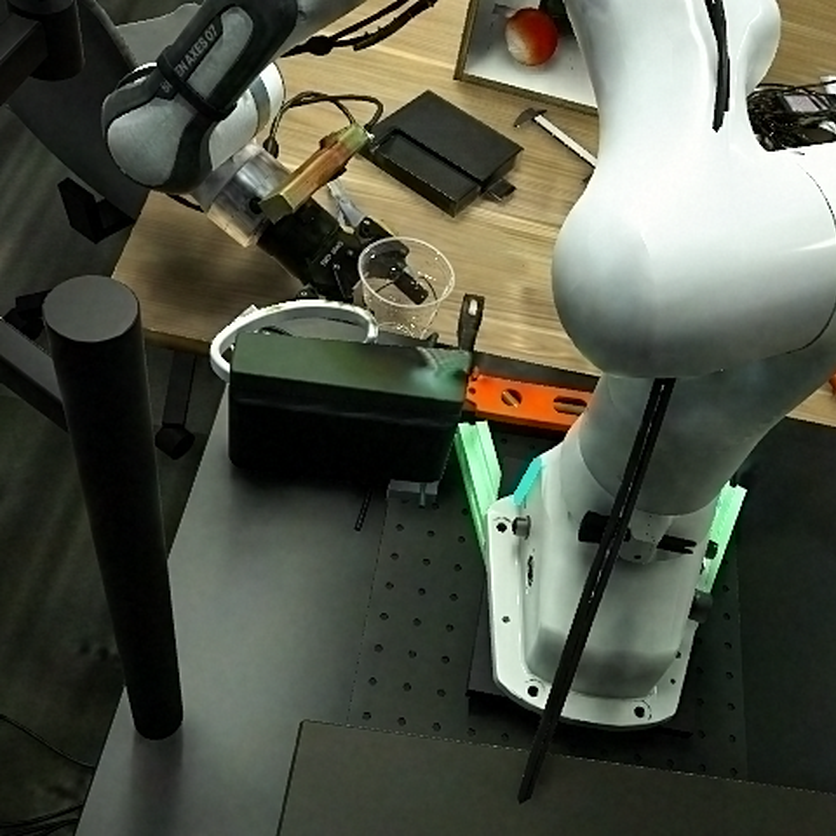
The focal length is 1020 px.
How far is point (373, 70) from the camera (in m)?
1.35
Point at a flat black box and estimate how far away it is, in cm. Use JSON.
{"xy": [439, 157], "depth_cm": 126.0}
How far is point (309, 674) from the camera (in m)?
0.75
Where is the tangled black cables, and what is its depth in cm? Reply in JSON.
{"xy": [789, 138], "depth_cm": 147.8}
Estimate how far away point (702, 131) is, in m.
0.50
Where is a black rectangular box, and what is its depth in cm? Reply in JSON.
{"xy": [270, 406], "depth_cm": 74.5}
